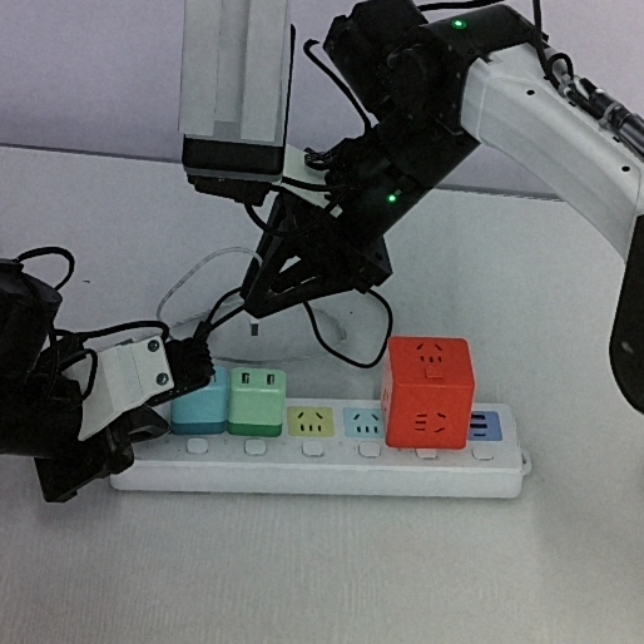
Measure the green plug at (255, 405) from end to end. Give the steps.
Actual size ≈ 5.0 cm
Opposite edges: (254, 435), (258, 368)
Size in pixels = √((258 − 254)² + (435 − 368)²) = 67 px
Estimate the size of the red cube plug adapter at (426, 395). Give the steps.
Actual size ≈ 8.2 cm
Opposite edges: (425, 448), (429, 337)
Size in pixels = √((429 − 425)² + (448 − 337)²) = 111 px
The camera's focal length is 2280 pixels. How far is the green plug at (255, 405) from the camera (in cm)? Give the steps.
Distance = focal length × actual size / size in pixels = 2280 × 5.0 / 67 = 170.1 cm
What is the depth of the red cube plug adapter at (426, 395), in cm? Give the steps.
Distance = focal length × actual size / size in pixels = 2280 × 8.2 / 111 = 168.4 cm
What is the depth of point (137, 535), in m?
1.605
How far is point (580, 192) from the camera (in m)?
1.368
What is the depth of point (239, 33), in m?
0.684
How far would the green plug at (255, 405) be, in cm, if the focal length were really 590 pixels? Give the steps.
Distance = focal length × actual size / size in pixels = 590 × 5.0 / 67 = 44.0 cm
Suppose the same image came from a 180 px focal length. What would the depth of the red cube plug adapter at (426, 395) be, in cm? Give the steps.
Distance = focal length × actual size / size in pixels = 180 × 8.2 / 111 = 13.3 cm
